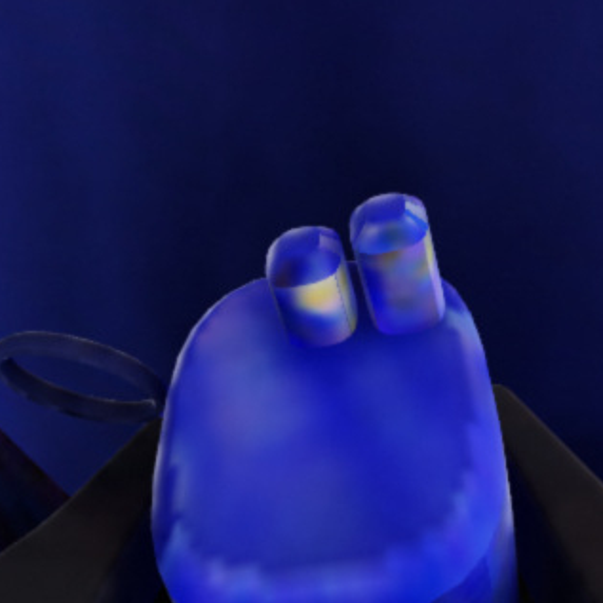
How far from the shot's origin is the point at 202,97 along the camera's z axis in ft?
0.572

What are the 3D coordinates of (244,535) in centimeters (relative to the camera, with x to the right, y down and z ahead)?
(-0.4, 1.6, 7.1)

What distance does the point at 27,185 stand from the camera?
19.5 cm

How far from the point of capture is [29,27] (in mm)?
180

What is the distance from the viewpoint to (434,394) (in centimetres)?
7.6

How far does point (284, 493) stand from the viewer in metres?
0.073

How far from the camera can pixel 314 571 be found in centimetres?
6.7

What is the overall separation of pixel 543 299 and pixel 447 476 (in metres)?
0.107

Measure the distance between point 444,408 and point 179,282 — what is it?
0.407 feet

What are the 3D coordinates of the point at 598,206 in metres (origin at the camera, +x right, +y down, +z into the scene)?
(0.050, -0.016, 0.161)

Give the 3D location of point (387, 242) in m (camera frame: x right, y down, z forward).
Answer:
(0.007, -0.005, 0.077)

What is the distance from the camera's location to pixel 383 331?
0.082 meters

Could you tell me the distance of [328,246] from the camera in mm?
81

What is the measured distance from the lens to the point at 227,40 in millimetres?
168
